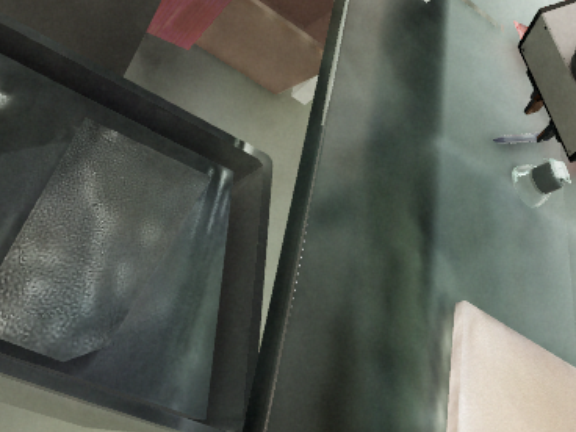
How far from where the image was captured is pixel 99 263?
0.569m

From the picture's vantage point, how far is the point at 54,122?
614 mm

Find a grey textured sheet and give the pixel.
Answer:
(77, 260)

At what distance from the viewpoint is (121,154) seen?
0.635 metres

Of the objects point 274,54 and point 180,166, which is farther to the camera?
point 274,54

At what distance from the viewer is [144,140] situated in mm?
670

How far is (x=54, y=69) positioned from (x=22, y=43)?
0.040m

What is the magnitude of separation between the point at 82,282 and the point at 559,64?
492 millimetres

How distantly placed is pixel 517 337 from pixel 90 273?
0.419 metres

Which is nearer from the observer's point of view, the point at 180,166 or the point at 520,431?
the point at 520,431

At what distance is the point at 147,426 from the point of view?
23.88 inches

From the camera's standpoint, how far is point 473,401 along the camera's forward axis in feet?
1.895

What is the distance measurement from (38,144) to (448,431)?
454 millimetres

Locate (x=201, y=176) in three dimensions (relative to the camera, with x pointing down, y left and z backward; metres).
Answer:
(-0.044, 0.093, -0.673)

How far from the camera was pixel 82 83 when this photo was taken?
0.644 meters

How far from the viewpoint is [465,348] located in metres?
0.597

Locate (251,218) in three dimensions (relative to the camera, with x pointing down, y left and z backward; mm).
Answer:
(1, 41, -696)
